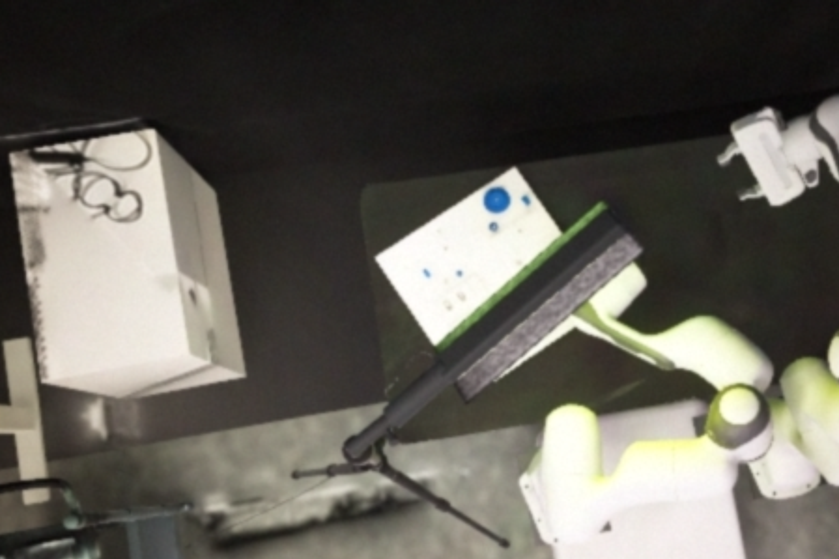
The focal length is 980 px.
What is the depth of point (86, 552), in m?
2.113
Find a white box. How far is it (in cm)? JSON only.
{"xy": [122, 253], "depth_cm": 237.3}
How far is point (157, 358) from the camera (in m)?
2.344
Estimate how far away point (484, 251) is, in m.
2.231
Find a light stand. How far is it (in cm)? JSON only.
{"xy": [475, 339], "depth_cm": 159.3}
